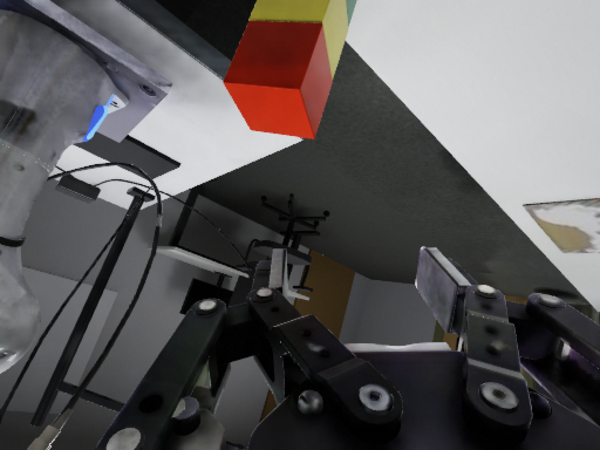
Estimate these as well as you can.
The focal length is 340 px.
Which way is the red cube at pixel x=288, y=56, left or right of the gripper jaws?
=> Pretty sure it's left.
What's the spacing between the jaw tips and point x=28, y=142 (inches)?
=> roughly 16.5 in
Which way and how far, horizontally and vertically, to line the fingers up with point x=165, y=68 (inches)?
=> Correction is 7.5 in left and 4.3 in up.
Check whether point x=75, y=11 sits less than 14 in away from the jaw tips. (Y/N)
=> N
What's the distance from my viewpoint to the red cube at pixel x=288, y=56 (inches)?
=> About 7.9 in.
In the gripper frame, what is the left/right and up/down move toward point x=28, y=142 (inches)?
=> Move 13.0 in left and 1.1 in up.
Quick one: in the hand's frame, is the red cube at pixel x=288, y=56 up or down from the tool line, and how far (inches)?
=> You'd move 3.9 in up.
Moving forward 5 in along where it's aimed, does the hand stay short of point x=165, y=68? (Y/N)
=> Y
